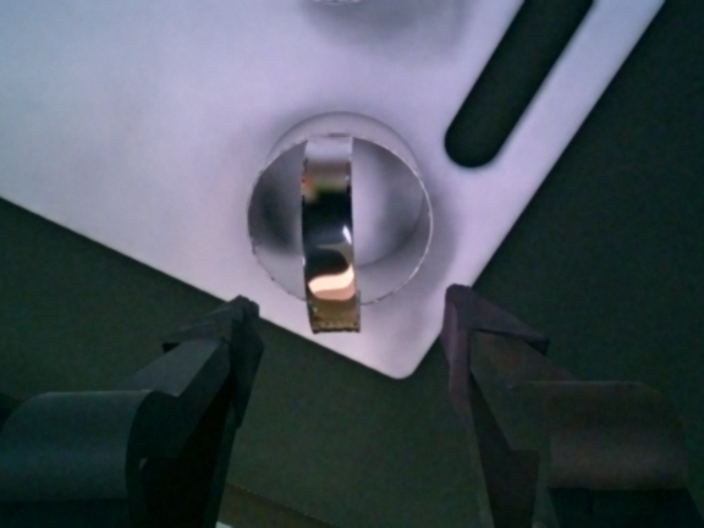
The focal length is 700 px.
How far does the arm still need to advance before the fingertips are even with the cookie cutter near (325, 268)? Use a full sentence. The gripper's remaining advance to be level with the cookie cutter near (325, 268) is 2.4 centimetres.
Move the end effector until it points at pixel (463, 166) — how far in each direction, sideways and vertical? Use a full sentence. The end effector points straight at pixel (463, 166) after shifting 4.1 centimetres to the right and 0.5 centimetres up.
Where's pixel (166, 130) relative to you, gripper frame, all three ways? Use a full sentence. Using the gripper's own axes, the move from the fingertips to pixel (166, 130) is 7.1 centimetres to the left, 2.0 centimetres up and 10.2 centimetres forward.
